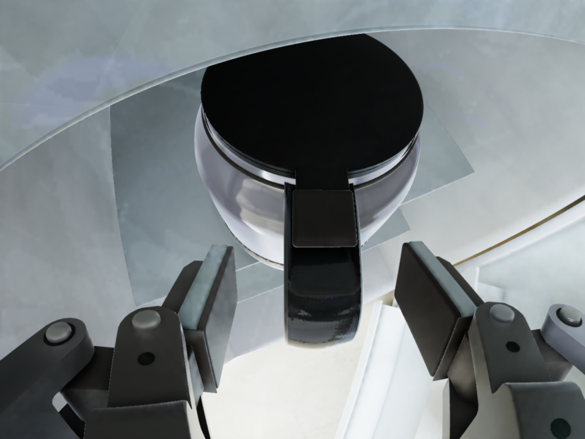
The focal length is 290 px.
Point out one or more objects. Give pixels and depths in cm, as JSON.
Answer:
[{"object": "glass coffee pot", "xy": [341, 115], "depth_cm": 12.4}]

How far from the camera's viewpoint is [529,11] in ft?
0.215

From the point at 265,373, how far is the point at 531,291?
58.0 centimetres

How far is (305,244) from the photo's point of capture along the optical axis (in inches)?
4.06

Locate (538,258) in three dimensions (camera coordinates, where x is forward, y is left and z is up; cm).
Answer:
(23.5, -26.9, -4.2)

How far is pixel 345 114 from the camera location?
0.407ft

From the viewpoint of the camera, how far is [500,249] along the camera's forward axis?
303 mm

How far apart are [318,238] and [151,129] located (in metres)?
0.302

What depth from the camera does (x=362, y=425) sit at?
491mm

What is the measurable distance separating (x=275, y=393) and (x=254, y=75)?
67.5 cm

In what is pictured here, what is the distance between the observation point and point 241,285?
0.464 metres

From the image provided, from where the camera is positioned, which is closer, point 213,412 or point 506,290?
point 506,290

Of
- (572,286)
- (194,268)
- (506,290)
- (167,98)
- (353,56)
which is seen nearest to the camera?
(194,268)

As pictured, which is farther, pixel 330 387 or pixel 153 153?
pixel 330 387

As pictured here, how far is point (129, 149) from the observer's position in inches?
11.95

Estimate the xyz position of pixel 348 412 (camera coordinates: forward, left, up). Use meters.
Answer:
(0.472, -0.109, -0.376)

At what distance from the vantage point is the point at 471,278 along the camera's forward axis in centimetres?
25.0

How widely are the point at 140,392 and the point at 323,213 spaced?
0.284ft
